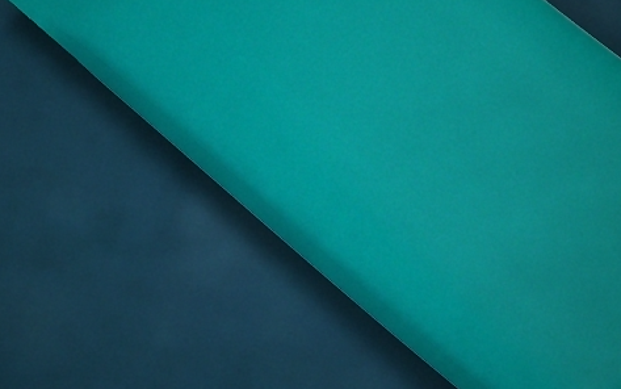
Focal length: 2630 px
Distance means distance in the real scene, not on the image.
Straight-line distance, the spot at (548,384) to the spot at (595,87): 7.6 cm.
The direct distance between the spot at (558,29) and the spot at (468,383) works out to 9.1 cm.
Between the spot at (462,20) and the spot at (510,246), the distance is 6.1 cm.
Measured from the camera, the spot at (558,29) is 60.2 cm away.
